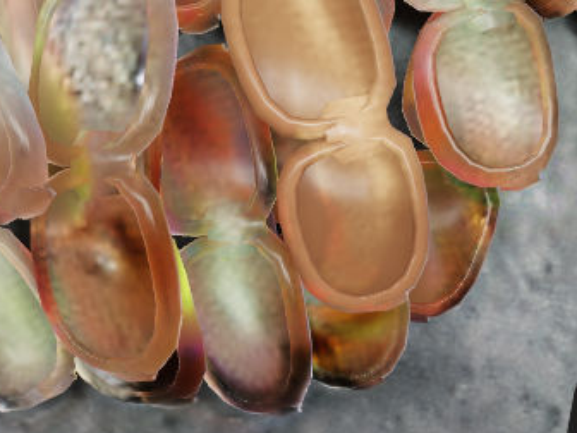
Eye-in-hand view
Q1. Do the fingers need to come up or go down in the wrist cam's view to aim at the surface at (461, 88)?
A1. up

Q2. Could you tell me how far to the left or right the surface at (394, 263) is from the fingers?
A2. 0.042 metres right

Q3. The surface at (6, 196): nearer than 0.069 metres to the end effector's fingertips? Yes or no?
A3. no

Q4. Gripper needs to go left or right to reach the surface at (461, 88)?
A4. right

